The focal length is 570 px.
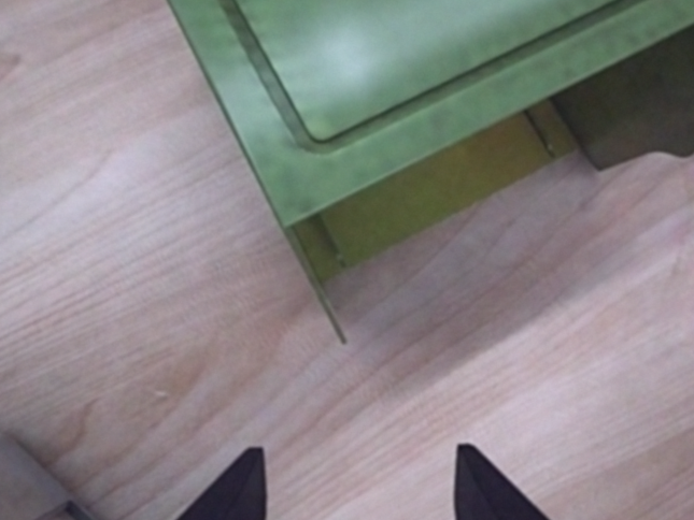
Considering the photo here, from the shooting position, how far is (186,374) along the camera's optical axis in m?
0.247

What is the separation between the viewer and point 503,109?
0.130 meters

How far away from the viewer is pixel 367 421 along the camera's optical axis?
24.4cm

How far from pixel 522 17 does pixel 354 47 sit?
0.042 m

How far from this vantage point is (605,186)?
0.259 metres

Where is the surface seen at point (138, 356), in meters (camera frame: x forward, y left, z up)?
(0.248, 0.087, -0.039)

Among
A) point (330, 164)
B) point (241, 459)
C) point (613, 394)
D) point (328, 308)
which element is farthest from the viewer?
point (613, 394)

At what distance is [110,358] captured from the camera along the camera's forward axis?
24.8 cm

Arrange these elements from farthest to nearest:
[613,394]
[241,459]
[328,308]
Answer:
[613,394]
[328,308]
[241,459]

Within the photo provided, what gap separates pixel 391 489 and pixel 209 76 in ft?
0.597

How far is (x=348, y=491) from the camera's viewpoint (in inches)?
9.48

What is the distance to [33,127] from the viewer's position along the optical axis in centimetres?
26.1

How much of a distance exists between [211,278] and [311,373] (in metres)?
0.059

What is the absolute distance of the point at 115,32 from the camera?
0.268 meters

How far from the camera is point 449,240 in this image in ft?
0.836

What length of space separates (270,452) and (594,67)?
0.624 feet

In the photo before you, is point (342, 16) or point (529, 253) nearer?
point (342, 16)

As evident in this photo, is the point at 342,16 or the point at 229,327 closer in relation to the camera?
the point at 342,16

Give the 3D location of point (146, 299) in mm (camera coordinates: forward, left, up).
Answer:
(251, 85, -16)

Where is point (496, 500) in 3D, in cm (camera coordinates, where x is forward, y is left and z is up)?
(8.2, -2.1, -3.4)

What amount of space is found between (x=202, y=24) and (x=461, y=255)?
15.7 cm

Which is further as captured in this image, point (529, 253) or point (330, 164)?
point (529, 253)

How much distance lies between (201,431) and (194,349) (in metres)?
0.033
